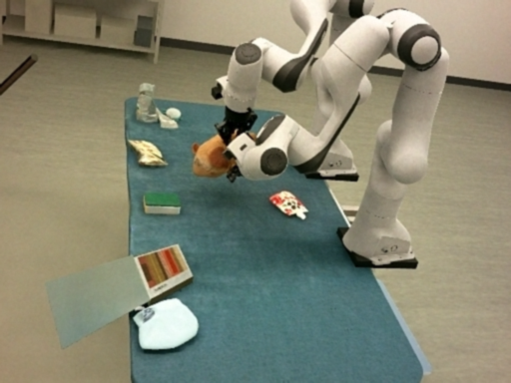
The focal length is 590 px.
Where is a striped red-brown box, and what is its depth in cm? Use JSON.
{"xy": [164, 273], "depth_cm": 150.4}
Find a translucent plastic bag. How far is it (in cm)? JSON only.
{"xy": [145, 94], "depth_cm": 220.5}
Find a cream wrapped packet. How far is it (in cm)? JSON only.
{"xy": [142, 147], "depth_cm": 205.9}
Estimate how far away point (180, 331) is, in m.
1.34
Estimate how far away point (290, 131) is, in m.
1.50
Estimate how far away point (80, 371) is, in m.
2.13
